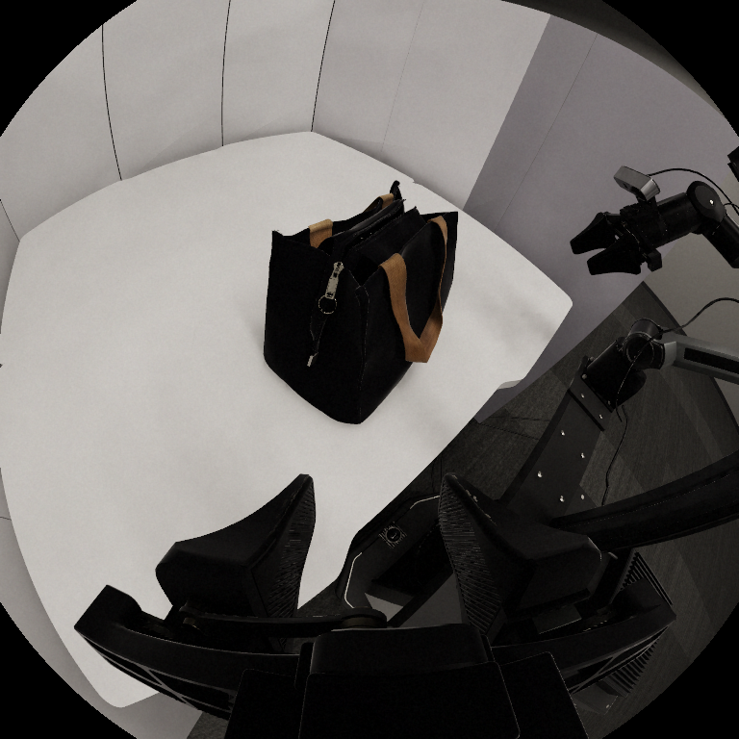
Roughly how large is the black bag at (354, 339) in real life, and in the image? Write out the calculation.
Real size ≈ 25.0 cm
Endpoints: (348, 423), (366, 207)
Size in the image = √((366 − 348)² + (423 − 207)²) = 217 px
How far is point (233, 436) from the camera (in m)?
0.324
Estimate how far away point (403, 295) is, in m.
0.277
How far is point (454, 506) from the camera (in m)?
0.095
